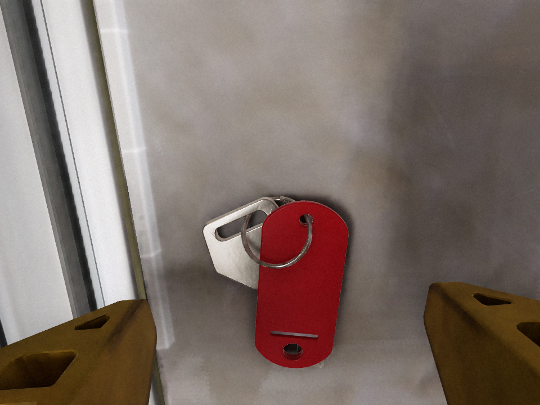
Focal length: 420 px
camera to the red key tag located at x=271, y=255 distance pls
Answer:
approx. 10.8 centimeters
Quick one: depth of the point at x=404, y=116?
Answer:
approx. 10.6 centimeters
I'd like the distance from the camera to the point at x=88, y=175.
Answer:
approx. 10.8 centimeters
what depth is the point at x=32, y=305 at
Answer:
approx. 11.7 centimeters
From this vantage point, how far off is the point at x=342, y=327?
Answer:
approx. 12.1 centimeters
